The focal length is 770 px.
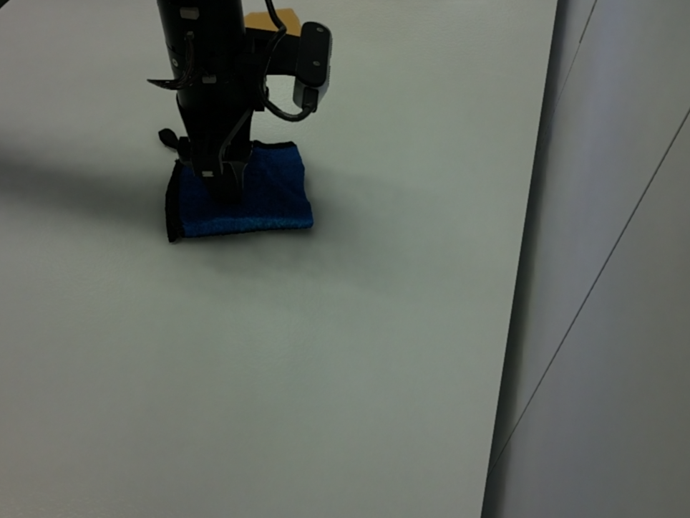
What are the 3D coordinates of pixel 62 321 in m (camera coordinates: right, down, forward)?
(-0.207, 0.046, 0.572)

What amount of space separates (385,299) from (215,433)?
17.4 cm

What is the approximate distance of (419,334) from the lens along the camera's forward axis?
1.959ft

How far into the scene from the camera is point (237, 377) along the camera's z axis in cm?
55.6

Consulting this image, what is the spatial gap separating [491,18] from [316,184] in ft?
1.19

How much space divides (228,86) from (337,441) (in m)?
0.26

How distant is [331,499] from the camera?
503 millimetres

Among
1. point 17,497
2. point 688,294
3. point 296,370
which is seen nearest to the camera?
point 688,294

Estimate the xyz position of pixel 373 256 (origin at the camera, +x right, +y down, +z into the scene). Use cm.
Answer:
(2.4, -0.2, 64.5)

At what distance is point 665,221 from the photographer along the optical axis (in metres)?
0.34

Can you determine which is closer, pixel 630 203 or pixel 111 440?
pixel 630 203

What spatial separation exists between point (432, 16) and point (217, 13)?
0.44 m

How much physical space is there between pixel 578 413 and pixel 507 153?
393mm

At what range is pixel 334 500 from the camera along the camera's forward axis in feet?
1.65

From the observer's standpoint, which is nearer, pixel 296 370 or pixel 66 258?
pixel 296 370

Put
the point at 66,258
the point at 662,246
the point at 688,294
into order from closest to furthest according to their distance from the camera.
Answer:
the point at 688,294, the point at 662,246, the point at 66,258

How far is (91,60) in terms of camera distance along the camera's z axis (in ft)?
2.55

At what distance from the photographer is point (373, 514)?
1.637 ft

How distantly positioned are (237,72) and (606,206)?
0.27 m

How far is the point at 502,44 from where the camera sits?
0.88 meters

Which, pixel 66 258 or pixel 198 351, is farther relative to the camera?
pixel 66 258

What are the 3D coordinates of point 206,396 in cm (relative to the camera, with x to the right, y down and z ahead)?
(-9.7, 9.6, 54.3)

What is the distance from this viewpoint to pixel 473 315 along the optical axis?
24.19 inches
